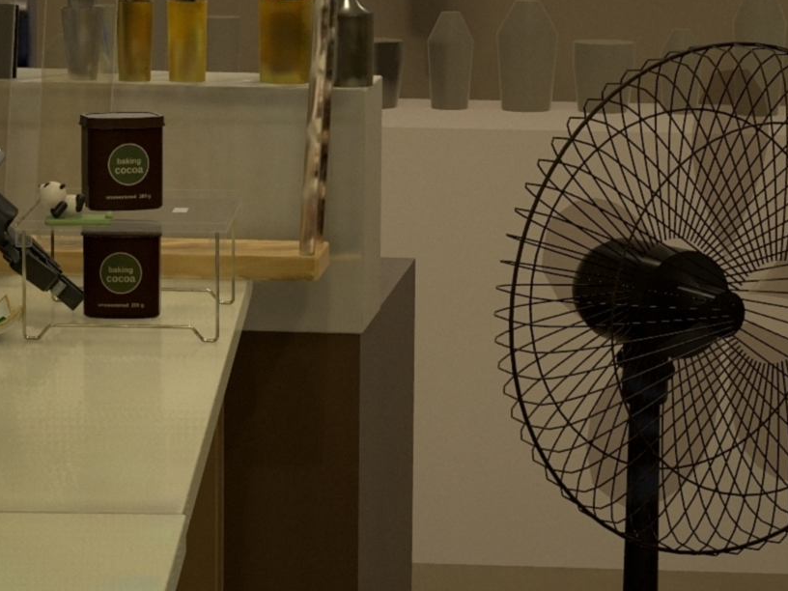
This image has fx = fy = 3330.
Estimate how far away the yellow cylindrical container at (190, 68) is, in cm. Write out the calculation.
True size ≈ 10.9 cm
Edges: (187, 1), (187, 82)
Size in pixels = 82 − 1 = 81 px
Distance = focal length × true size / size in pixels = 3330 × 10.9 / 81 = 448.1 cm
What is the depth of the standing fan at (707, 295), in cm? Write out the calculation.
True size ≈ 63.4 cm
Edges: (707, 44), (707, 555)
Size in pixels = 555 − 44 = 511 px
Distance = focal length × true size / size in pixels = 3330 × 63.4 / 511 = 413.2 cm
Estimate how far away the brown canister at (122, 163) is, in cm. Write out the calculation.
True size ≈ 9.8 cm
Edges: (122, 128), (122, 210)
Size in pixels = 210 − 128 = 82 px
Distance = focal length × true size / size in pixels = 3330 × 9.8 / 82 = 398.0 cm
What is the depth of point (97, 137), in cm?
395.9
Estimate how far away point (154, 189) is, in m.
3.99
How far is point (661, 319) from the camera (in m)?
4.22
